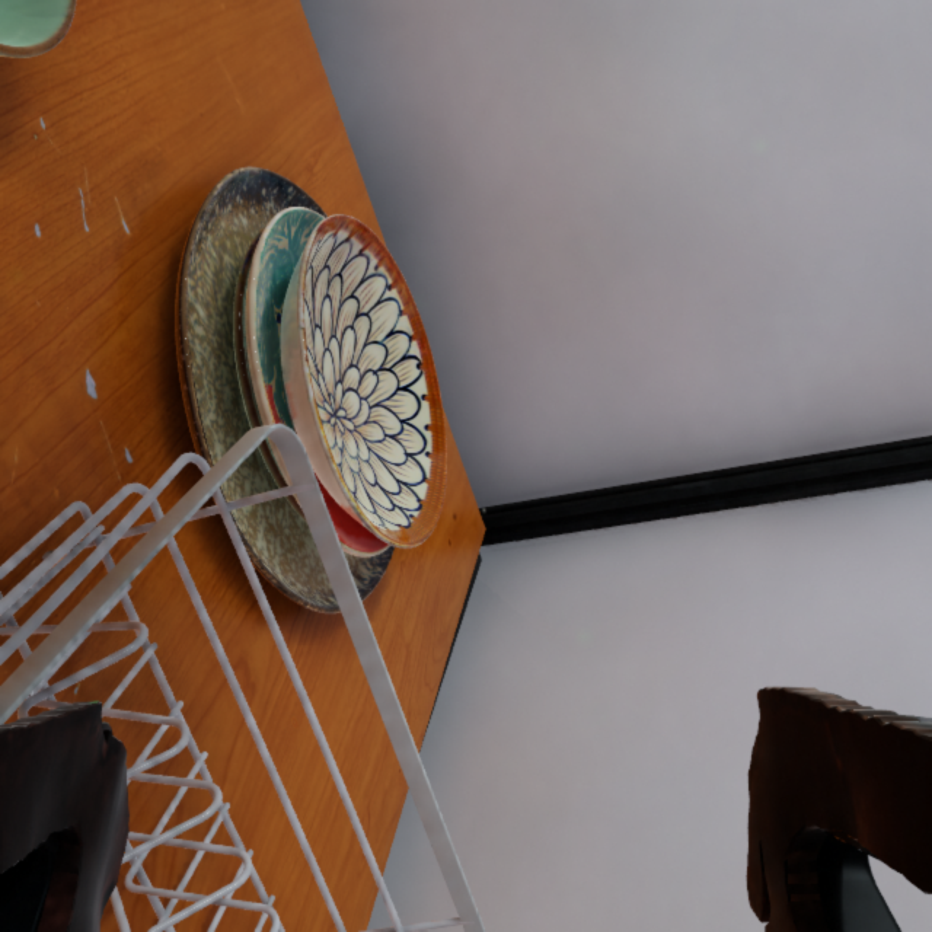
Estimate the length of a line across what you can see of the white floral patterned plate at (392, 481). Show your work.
Actual size ≈ 19.3 cm
Edges: (320, 222), (401, 547)
Size in pixels = √((401 - 320)² + (547 - 222)²) = 335 px
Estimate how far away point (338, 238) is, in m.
0.626
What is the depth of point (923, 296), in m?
0.872
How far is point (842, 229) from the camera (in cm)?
85.8
